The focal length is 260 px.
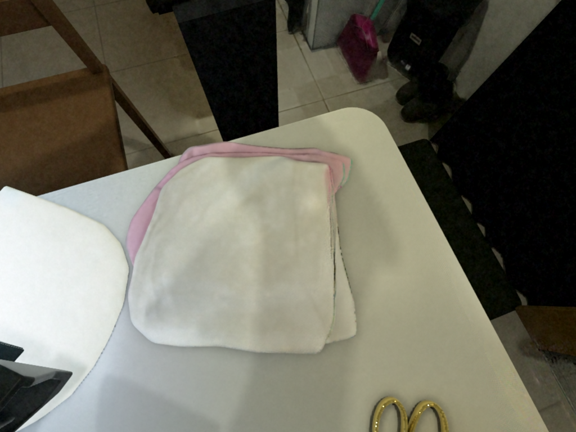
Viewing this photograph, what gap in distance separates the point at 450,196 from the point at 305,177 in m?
1.039

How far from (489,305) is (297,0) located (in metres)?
1.514

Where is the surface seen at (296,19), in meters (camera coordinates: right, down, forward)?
(0.039, -0.945, 1.272)

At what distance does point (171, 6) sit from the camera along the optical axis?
362 mm

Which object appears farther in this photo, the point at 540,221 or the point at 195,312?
the point at 540,221

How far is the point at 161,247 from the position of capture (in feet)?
0.806

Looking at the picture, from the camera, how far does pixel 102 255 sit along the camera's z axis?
0.255 m

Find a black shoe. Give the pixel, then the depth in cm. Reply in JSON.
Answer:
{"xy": [403, 96], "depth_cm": 118.6}

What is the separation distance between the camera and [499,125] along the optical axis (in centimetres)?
86.0

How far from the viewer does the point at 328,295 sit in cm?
24.3

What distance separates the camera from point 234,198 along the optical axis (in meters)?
0.262

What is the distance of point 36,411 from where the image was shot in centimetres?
15.2

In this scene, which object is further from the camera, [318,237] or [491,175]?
[491,175]

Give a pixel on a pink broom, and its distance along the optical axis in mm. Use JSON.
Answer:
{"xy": [361, 45], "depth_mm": 1163}

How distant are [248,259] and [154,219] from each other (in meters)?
0.099

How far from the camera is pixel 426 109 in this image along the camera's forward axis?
1148 mm

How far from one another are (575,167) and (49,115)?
133.5 cm

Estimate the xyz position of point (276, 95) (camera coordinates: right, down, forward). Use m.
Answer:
(-0.024, -0.250, 0.549)
